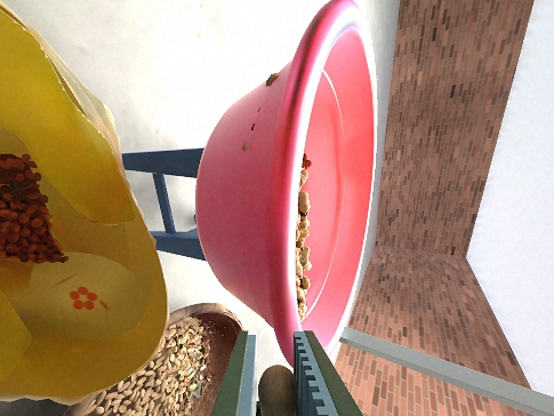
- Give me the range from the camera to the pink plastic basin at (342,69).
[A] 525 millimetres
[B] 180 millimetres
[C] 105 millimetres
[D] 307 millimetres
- D
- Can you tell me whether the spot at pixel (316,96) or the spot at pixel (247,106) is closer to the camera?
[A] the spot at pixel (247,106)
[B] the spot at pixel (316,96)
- A
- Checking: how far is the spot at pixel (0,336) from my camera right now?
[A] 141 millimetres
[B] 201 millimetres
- A
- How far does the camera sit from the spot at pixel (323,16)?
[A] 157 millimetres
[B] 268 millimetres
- A
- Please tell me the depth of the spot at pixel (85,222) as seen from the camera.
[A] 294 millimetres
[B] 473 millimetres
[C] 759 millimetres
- A
